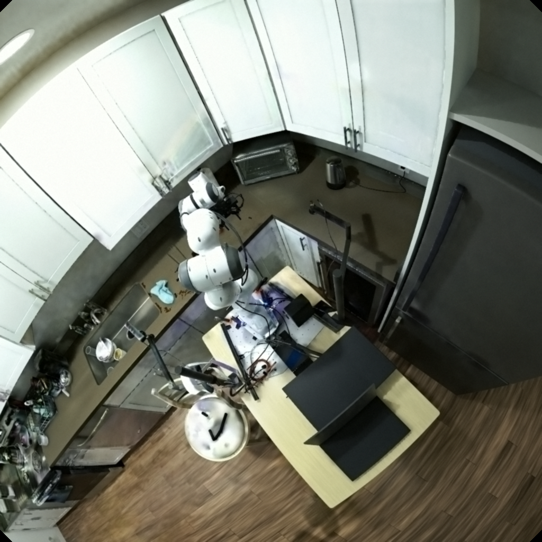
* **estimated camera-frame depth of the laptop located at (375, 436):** 37.3 inches.
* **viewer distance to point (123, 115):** 36.4 inches.
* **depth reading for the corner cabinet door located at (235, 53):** 37.5 inches.
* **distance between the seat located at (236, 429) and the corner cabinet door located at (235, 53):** 80.2 inches.
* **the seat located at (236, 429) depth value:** 51.5 inches.
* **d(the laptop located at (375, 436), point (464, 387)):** 35.2 inches.
